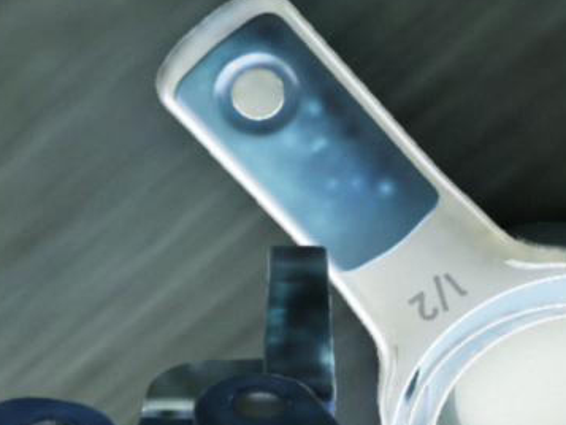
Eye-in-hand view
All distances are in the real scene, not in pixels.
Operator: Checking: how far is the point at (68, 7) from the point at (289, 134)? Answer in a sentence.
Robot: The estimated distance from the point at (289, 134) to the point at (68, 7) is 58 millimeters.
Operator: Camera distance of the point at (68, 7)? Tell me briefly.
Robot: The scene depth at the point at (68, 7) is 246 millimeters.
Operator: So how far away from us is the point at (192, 370) in this picture? Tell me briefly.
Robot: The point at (192, 370) sits 136 millimeters from the camera.
Operator: dist the point at (51, 335) to the point at (192, 370)? Answer in a sentence.
Robot: Between the point at (51, 335) and the point at (192, 370), the distance is 142 millimeters.
